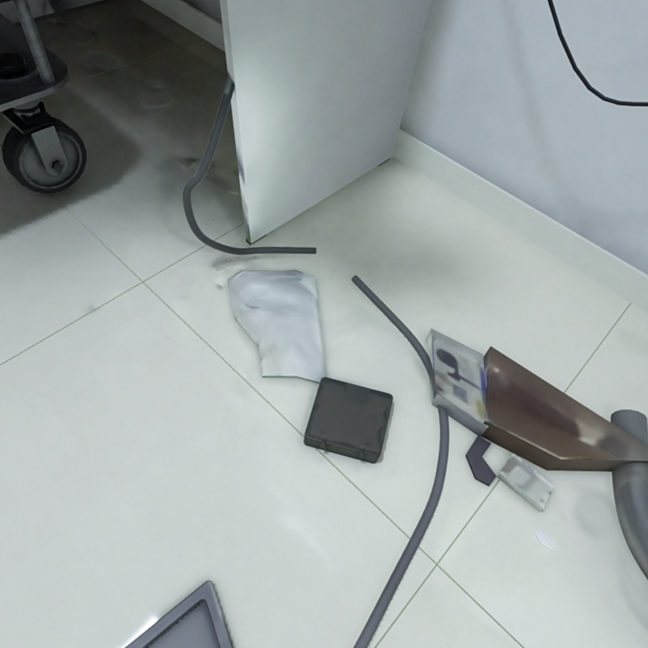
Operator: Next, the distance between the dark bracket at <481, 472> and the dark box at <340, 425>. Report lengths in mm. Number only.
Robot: 232
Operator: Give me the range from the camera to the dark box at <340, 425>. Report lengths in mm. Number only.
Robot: 780
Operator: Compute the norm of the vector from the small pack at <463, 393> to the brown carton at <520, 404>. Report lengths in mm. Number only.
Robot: 92
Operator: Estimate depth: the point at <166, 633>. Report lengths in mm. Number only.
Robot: 620
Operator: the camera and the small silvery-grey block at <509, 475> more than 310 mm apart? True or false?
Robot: True
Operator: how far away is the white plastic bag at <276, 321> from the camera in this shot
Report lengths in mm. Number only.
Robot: 881
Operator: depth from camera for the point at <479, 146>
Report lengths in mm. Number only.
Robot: 1092
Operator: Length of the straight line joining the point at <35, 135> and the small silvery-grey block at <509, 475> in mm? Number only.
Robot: 1019
